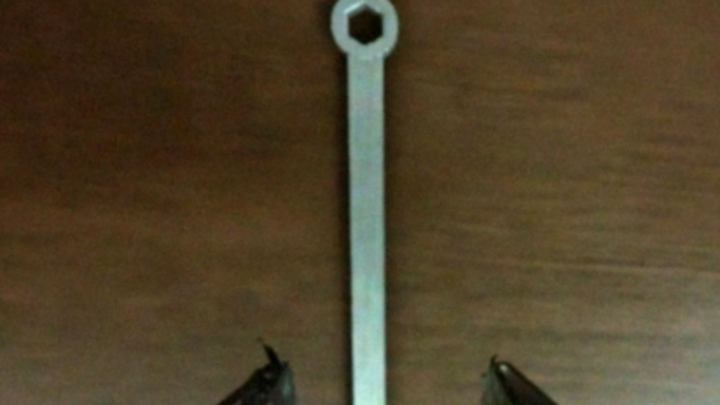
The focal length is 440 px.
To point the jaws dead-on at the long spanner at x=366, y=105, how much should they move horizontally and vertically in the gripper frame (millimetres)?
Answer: 10 millimetres to the left and 45 millimetres up
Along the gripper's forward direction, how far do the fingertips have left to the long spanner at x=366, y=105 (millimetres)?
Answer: 79 millimetres
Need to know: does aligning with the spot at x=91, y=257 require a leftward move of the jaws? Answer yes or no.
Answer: yes
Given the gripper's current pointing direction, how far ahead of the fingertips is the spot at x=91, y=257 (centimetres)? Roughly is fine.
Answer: 7 centimetres
